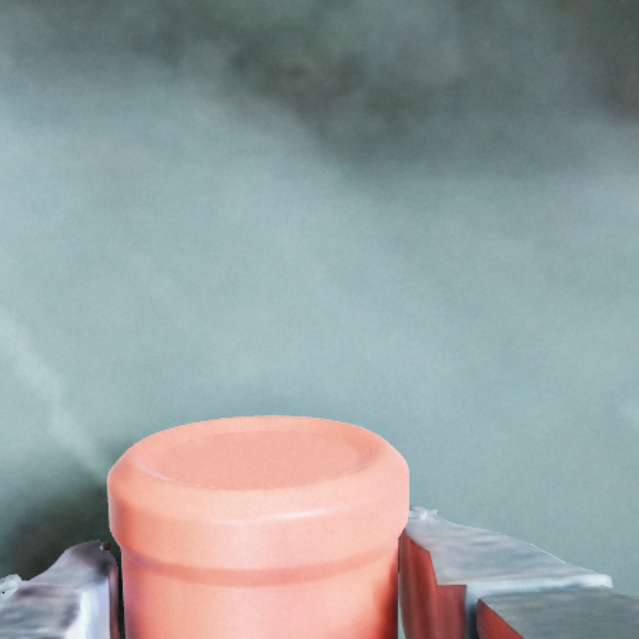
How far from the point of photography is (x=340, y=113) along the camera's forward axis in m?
0.17

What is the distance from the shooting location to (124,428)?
179 millimetres

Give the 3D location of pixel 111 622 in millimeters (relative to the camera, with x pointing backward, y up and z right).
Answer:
(-141, -32, -22)

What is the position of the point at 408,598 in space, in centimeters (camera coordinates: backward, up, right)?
(-14.2, -2.9, 0.9)

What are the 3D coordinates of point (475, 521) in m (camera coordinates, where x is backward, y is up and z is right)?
(-0.186, -0.027, 0.021)

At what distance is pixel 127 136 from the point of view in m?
0.17

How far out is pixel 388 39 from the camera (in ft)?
0.56

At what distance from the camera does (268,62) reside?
6.70 inches

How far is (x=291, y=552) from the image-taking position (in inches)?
4.88

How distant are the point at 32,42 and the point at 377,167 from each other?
0.05 meters

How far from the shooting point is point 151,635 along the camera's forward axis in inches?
5.14

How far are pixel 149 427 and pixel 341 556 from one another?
5.9cm

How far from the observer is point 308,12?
6.67 inches

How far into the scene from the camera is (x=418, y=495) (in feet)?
0.60
